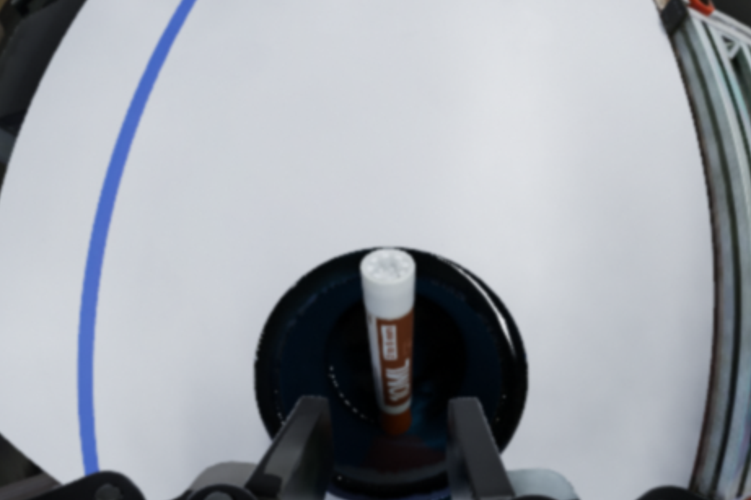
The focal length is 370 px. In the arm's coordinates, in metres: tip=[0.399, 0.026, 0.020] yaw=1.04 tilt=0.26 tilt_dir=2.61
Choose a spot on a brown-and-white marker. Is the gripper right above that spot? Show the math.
Brown-and-white marker: pixel (391, 267)
Spot straight below the gripper: (397, 383)
Gap right in the image ≈ -0.002 m
Gap up in the image ≈ 0.046 m
Image right, in the arm's axes = (cos(yaw), sin(yaw)) = (cos(1.04), sin(1.04)) = (0.506, 0.862)
Image up, in the arm's axes = (-sin(yaw), cos(yaw)) = (-0.862, 0.506)
Move = gap right × image right + gap up × image up = -0.002 × (0.506, 0.862) + 0.046 × (-0.862, 0.506) = (-0.041, 0.022) m
Goal = tip + move = (0.399, 0.026) + (-0.041, 0.022) = (0.358, 0.048) m
Length of the move = √((-0.041)² + 0.022²) = 0.047 m
Lined up (within 0.02 m)? 0.047 ≥ 0.02, so no
